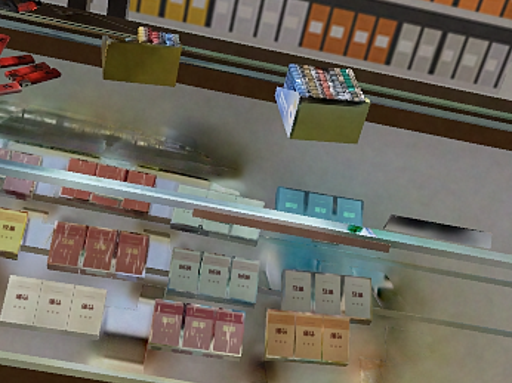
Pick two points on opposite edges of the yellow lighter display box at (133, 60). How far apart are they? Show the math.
Actual size ≈ 13.6 cm
Opposite edges: (102, 57), (178, 66)
Size in the image = √((178 - 102)² + (66 - 57)²) = 77 px
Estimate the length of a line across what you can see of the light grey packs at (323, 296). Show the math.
Actual size ≈ 16.6 cm
Opposite edges: (282, 292), (371, 301)
Size in the image = √((371 - 282)² + (301 - 292)²) = 89 px
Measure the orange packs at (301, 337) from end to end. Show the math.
Actual size ≈ 15.3 cm
Opposite edges: (264, 334), (348, 341)
Size in the image = √((348 - 264)² + (341 - 334)²) = 84 px
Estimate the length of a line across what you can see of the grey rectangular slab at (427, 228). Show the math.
Actual size ≈ 17.5 cm
Opposite edges: (388, 221), (490, 240)
Size in the image = √((490 - 388)² + (240 - 221)²) = 104 px
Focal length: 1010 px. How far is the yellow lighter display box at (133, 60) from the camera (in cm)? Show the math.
Distance from the camera = focal length · actual size / size in the image = 1010 · 13.6 / 77 = 178.4 cm
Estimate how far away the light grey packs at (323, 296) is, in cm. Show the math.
Distance from the camera = focal length · actual size / size in the image = 1010 · 16.6 / 89 = 188.4 cm
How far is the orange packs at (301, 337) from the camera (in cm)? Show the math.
Distance from the camera = focal length · actual size / size in the image = 1010 · 15.3 / 84 = 184.0 cm
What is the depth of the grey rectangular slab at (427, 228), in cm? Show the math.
Distance from the camera = focal length · actual size / size in the image = 1010 · 17.5 / 104 = 170.0 cm
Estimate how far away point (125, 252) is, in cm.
182.1
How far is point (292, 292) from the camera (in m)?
1.853
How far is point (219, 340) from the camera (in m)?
1.777
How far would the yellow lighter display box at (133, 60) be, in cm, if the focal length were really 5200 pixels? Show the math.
Distance from the camera = focal length · actual size / size in the image = 5200 · 13.6 / 77 = 918.4 cm
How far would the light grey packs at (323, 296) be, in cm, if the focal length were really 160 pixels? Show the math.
Distance from the camera = focal length · actual size / size in the image = 160 · 16.6 / 89 = 29.8 cm
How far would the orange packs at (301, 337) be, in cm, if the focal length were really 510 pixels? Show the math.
Distance from the camera = focal length · actual size / size in the image = 510 · 15.3 / 84 = 92.9 cm
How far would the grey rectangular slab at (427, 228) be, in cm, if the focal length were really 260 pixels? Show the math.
Distance from the camera = focal length · actual size / size in the image = 260 · 17.5 / 104 = 43.8 cm
